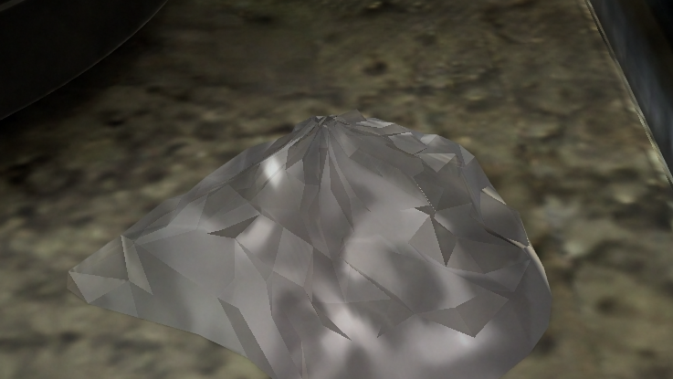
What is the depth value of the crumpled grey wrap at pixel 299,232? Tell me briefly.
Somewhere near 250 millimeters.

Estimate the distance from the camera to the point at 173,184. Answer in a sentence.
I'd say 292 millimeters.

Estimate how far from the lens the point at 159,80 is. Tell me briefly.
321 millimeters or so.

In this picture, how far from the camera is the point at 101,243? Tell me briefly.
279 millimeters, roughly.

